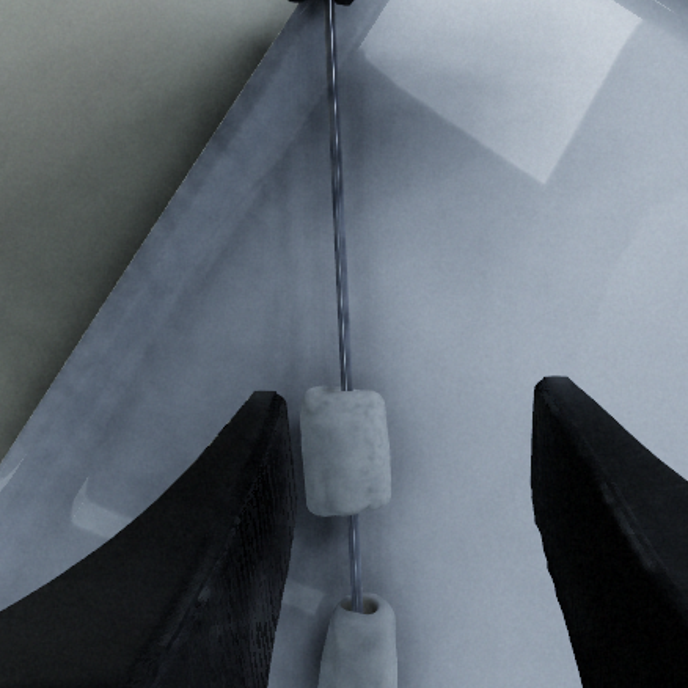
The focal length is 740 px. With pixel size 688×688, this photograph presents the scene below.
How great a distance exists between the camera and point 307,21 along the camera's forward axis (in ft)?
0.566

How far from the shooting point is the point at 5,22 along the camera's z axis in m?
0.178

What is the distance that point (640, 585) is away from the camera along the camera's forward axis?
0.070 m

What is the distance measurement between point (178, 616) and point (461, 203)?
139 millimetres

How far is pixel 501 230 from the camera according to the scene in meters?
0.185

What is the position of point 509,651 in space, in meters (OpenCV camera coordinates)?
(0.040, 0.074, 0.185)

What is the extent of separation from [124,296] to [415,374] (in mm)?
72

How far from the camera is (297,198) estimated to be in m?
0.181

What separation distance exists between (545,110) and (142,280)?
11.1 centimetres

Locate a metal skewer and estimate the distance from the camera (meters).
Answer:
(330, 52), 0.155 meters

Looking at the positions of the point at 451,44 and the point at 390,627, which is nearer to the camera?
the point at 390,627

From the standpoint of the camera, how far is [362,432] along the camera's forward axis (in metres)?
0.155

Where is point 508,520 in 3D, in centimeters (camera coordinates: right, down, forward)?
(4.0, 4.3, 18.5)

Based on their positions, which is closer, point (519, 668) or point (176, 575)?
point (176, 575)

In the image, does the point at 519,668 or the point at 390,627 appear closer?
the point at 390,627

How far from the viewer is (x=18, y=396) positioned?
17.9cm

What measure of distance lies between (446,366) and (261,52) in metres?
0.093

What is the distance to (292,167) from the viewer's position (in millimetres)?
181
